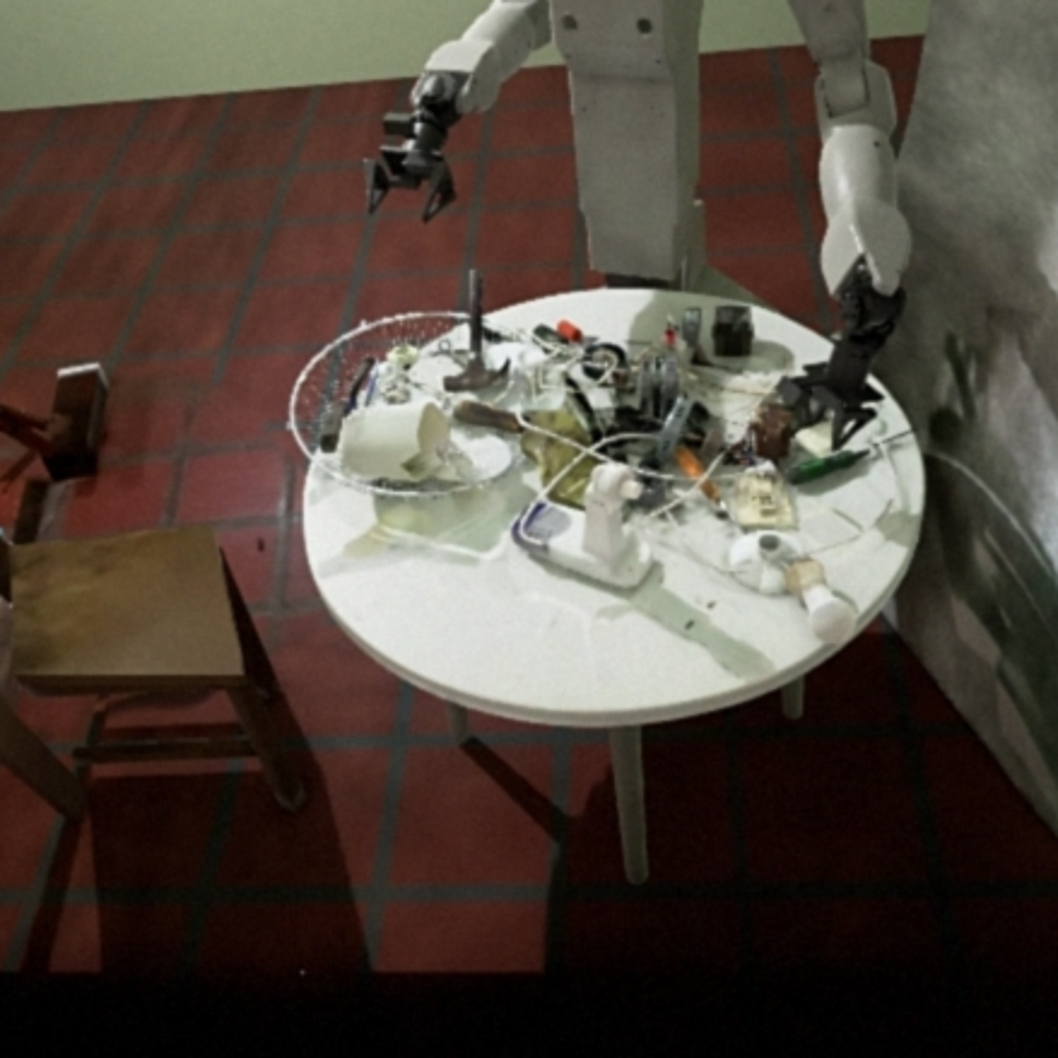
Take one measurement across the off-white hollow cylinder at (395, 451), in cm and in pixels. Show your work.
Actual span ≈ 11.2 cm
Endpoints: (395, 404), (395, 479)
Apparent span = 479 - 404 = 75 px
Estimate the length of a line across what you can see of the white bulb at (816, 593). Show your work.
Actual span ≈ 12.9 cm
Endpoints: (797, 561), (844, 640)
Apparent span = √((844 - 797)² + (640 - 561)²) = 92 px
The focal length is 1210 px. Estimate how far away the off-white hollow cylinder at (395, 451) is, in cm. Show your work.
Distance from the camera = focal length · actual span / apparent span = 1210 · 11.2 / 75 = 180.7 cm
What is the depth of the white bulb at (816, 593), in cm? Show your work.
Distance from the camera = focal length · actual span / apparent span = 1210 · 12.9 / 92 = 169.7 cm
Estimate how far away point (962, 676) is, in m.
2.270
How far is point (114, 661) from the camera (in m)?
2.038
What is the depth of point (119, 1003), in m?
2.111
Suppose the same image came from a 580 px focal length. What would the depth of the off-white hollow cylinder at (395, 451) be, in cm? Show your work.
Distance from the camera = focal length · actual span / apparent span = 580 · 11.2 / 75 = 86.6 cm
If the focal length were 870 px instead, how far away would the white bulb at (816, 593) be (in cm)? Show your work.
Distance from the camera = focal length · actual span / apparent span = 870 · 12.9 / 92 = 122.0 cm
